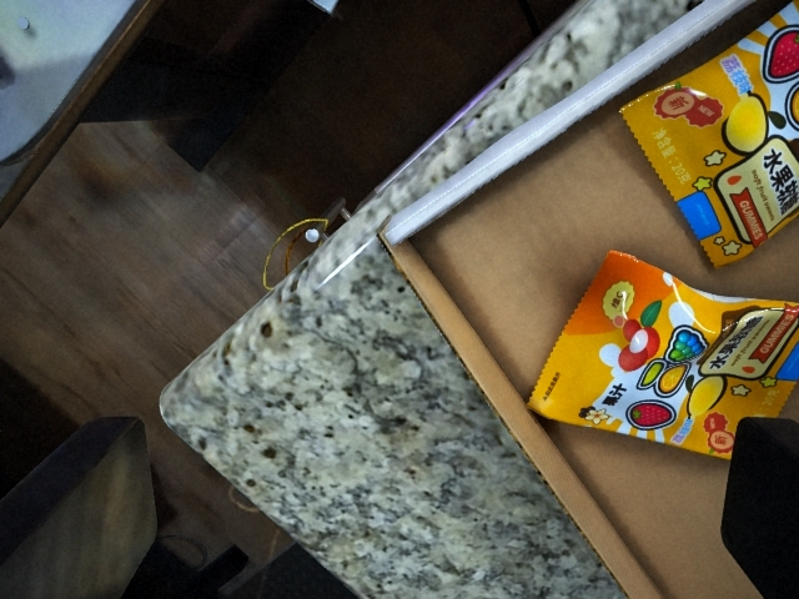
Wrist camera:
For alignment with the spot at pixel <290, 456>, how should the TCP move sideways and vertically in the tool frame?
A. 6.3 cm to the right, 11.5 cm down B. 6.3 cm to the left, 11.5 cm down C. 6.3 cm to the right, 11.5 cm up D. 6.3 cm to the left, 11.5 cm up
B
For alignment with the spot at pixel <714, 447>, how should the TCP move sideways and vertically in the tool frame?
A. 14.7 cm to the right, 9.8 cm down B. 14.7 cm to the left, 9.8 cm down C. 14.7 cm to the left, 9.8 cm up D. 14.7 cm to the right, 9.8 cm up
A
In this wrist-cam shot, is the spot at pixel <772, 371> on the left or the right side of the fingers?
A. left B. right
B
